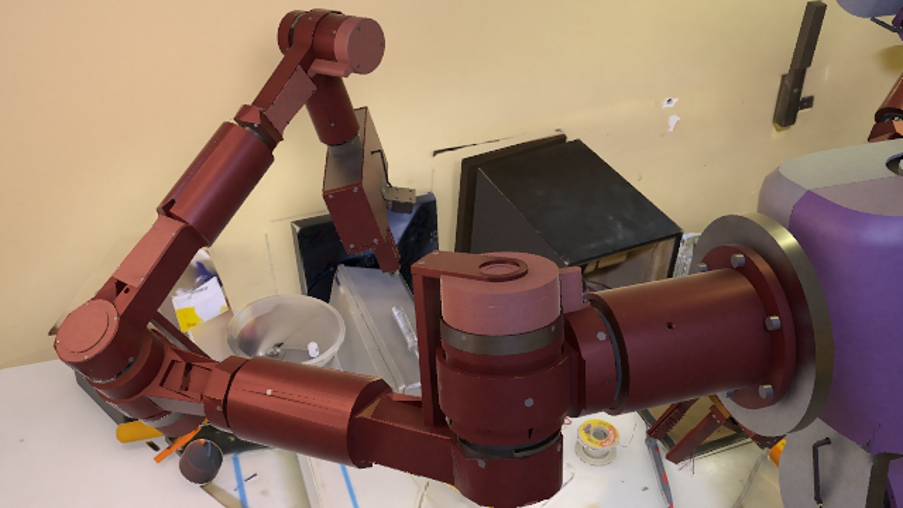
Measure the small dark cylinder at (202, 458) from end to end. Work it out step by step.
Actual size ≈ 5.1 cm
Edge pixels: (189, 481), (212, 442)
Apparent size = √((212 - 189)² + (481 - 442)²) = 45 px
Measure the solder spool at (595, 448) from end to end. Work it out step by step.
Actual size ≈ 5.7 cm
Edge pixels: (593, 465), (601, 419)
Apparent size = √((601 - 593)² + (465 - 419)²) = 47 px
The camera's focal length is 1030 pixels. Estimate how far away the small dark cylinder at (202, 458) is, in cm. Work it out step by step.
Distance from the camera = focal length · actual size / apparent size = 1030 · 5.1 / 45 = 116.7 cm
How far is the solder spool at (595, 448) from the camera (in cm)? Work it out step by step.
Distance from the camera = focal length · actual size / apparent size = 1030 · 5.7 / 47 = 124.9 cm
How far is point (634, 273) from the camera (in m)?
1.344
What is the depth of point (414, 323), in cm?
133.4
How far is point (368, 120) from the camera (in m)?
1.175
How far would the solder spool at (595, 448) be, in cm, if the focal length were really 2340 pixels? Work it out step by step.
Distance from the camera = focal length · actual size / apparent size = 2340 · 5.7 / 47 = 283.8 cm
